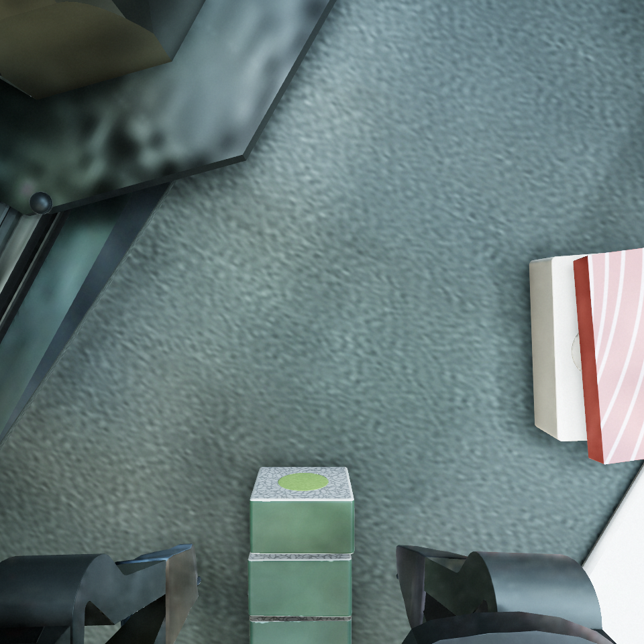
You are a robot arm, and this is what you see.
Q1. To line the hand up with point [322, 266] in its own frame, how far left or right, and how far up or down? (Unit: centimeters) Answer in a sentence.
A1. Aligning the claw with point [322, 266] in the gripper frame takes 0.9 cm right and 10.8 cm up.

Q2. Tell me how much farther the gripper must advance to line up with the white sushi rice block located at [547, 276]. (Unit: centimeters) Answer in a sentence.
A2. Projected onto the approach axis, the distance from the fingertips to the white sushi rice block located at [547, 276] comes to 1.6 cm.

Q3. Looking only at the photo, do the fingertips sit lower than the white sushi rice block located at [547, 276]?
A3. Yes.

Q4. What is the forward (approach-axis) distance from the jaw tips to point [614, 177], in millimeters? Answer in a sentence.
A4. The approach-axis offset between the TCP and point [614, 177] is 27 mm.

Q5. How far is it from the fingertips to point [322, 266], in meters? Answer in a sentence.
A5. The separation between the fingertips and point [322, 266] measures 0.114 m.

